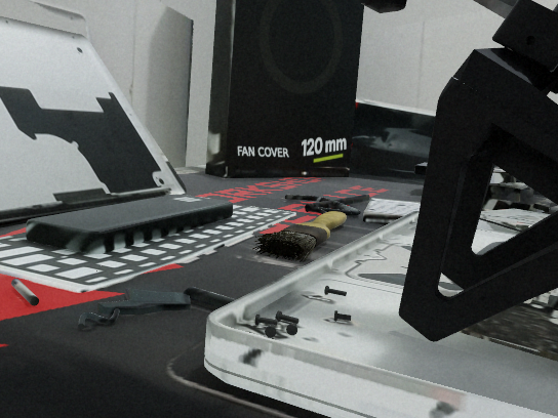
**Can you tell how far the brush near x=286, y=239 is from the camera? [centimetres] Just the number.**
37.0

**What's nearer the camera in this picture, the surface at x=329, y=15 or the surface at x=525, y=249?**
surface at x=525, y=249

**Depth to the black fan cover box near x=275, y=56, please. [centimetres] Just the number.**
79.5

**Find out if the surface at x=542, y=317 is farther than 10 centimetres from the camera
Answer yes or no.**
Yes.

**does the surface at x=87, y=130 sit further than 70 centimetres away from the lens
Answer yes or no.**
No.

